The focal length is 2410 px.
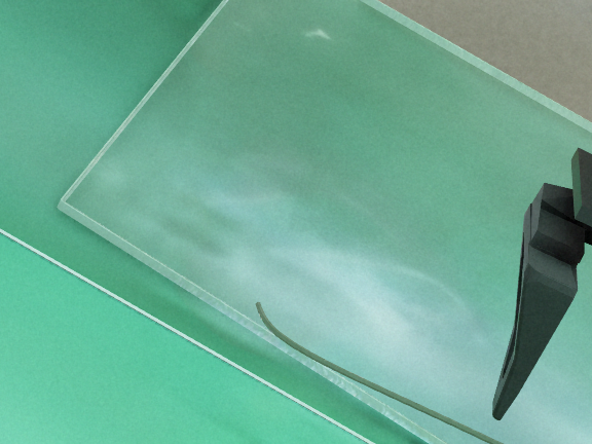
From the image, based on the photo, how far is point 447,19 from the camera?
57.06 inches

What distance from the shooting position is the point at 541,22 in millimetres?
1432

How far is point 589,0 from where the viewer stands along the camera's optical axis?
1.415 meters

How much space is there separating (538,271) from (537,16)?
0.572m

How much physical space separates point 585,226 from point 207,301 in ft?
0.565

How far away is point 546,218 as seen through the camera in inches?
35.96

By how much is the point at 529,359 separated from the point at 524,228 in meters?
0.052

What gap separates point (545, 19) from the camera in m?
1.430

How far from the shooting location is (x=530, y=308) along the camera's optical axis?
2.918 ft

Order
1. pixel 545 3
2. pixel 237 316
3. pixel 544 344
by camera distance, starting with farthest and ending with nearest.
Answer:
pixel 545 3, pixel 237 316, pixel 544 344

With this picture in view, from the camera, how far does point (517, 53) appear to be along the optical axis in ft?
4.749

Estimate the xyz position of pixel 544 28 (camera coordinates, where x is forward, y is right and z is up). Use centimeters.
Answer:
(143.3, 14.8, 11.5)

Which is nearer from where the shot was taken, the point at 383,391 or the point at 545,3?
the point at 383,391

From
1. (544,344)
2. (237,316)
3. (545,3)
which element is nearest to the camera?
(544,344)

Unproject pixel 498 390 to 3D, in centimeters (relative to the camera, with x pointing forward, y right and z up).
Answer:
(93.2, 7.9, -6.5)

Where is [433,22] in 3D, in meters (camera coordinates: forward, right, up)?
(1.453, 0.083, 0.121)

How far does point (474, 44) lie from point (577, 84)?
66 millimetres

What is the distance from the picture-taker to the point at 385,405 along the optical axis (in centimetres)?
99.4

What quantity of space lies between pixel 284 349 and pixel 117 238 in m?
0.084

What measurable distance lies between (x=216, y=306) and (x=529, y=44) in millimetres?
492

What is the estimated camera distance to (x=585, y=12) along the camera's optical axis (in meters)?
1.420

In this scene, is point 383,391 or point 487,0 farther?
point 487,0

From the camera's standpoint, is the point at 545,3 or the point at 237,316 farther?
the point at 545,3
